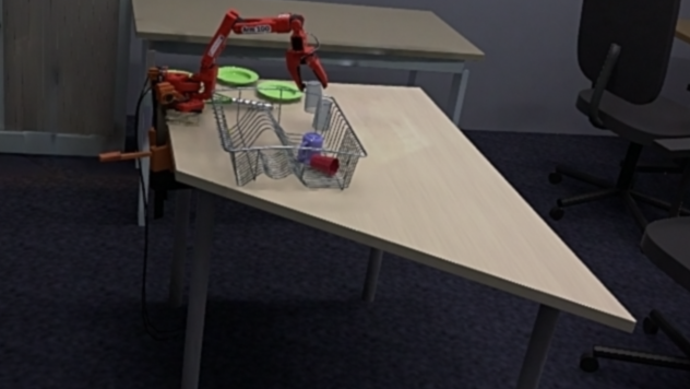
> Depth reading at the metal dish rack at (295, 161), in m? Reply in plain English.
From where the picture was taken, the metal dish rack at (295, 161) is about 1.84 m away.
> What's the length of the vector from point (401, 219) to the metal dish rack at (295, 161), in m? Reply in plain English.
The 3D distance between point (401, 219) and the metal dish rack at (295, 161) comes to 0.30 m.
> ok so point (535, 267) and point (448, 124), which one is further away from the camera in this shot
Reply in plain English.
Between point (535, 267) and point (448, 124), the more distant from the lens is point (448, 124).
